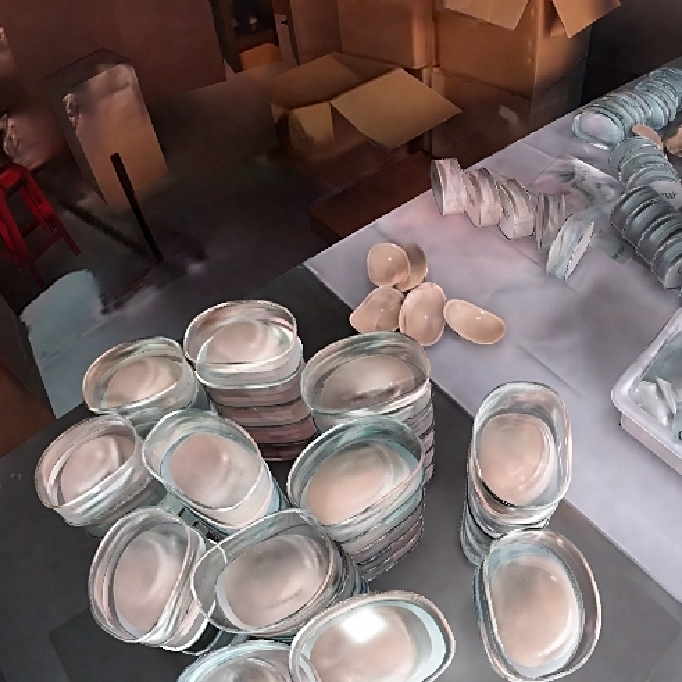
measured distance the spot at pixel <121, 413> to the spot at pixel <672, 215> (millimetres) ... 1188
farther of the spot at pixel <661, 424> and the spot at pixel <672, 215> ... spot at pixel <672, 215>
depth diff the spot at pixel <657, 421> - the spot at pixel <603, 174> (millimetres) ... -560
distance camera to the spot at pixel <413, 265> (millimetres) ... 1159
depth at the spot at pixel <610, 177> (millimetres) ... 1305
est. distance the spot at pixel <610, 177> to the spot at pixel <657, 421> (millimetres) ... 852
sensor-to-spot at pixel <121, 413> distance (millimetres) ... 693
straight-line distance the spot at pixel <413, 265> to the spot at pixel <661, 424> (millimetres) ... 629
